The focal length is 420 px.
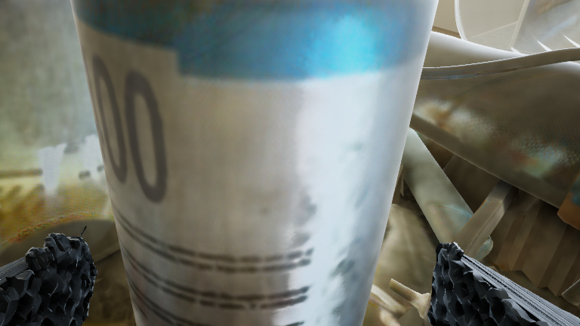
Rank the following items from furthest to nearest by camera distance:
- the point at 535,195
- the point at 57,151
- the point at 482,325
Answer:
the point at 535,195 > the point at 57,151 > the point at 482,325

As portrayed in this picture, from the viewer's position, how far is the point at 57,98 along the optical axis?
6.14 inches

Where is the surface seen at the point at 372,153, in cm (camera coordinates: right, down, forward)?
(1.4, -0.2, 7.5)

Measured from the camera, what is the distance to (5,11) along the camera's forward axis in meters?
0.133

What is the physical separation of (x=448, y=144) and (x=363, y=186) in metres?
0.150

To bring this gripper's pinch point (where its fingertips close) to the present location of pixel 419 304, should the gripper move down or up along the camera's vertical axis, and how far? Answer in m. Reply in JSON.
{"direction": "down", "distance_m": 0.030}

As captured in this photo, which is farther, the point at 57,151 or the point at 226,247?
the point at 57,151

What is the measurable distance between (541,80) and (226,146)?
6.73 inches

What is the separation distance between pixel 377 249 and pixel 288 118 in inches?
1.94

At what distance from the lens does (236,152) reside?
2.53 inches

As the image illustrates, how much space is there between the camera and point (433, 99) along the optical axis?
20.6 cm

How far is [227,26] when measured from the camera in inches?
2.13

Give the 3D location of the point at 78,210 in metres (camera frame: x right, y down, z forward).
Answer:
(-0.092, 0.021, 0.185)

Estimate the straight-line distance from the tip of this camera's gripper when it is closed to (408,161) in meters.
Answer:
0.188

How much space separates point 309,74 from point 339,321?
0.062 metres

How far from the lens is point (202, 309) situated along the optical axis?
0.083m

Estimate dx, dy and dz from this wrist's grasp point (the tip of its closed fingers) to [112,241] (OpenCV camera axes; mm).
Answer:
(-80, 14, 106)

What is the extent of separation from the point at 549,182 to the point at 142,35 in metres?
0.184

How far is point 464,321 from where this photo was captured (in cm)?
8.4

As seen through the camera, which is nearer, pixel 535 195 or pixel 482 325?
pixel 482 325

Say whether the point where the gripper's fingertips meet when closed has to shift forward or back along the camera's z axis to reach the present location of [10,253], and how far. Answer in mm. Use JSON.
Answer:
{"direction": "forward", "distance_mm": 82}

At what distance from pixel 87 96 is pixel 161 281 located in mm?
108

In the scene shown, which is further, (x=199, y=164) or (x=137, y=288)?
(x=137, y=288)

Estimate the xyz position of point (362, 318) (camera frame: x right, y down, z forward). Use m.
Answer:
(0.019, 0.041, 0.112)

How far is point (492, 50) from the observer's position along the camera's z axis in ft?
0.692

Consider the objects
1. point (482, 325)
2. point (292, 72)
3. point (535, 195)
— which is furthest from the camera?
point (535, 195)

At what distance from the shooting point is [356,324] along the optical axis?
0.349 ft
